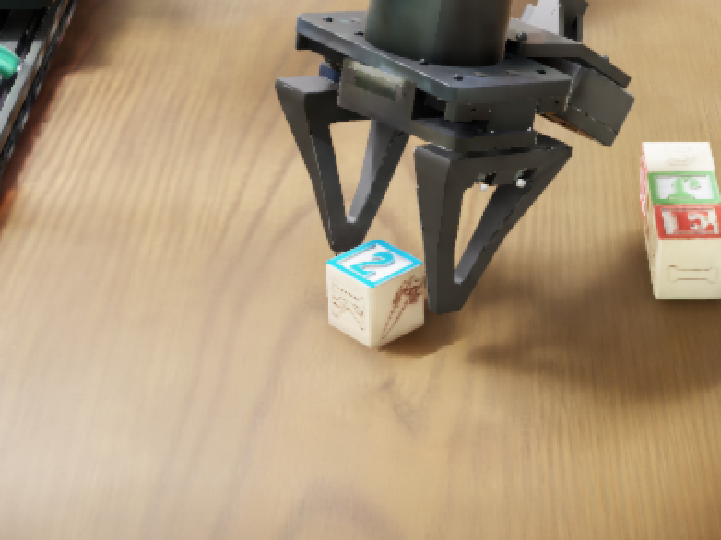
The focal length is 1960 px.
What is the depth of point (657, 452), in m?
0.746
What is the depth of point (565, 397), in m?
0.779
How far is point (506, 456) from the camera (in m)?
0.747
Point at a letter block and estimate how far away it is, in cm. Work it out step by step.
Position in the image: (703, 246)
Edge pixels: (689, 205), (689, 298)
Apparent span = 298 - 205 = 93 px
Actual span ~ 4.1 cm
Distance = focal length * actual span / apparent span = 1960 * 4.1 / 93 = 86.4 cm
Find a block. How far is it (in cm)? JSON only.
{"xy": [675, 190], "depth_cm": 85.7}
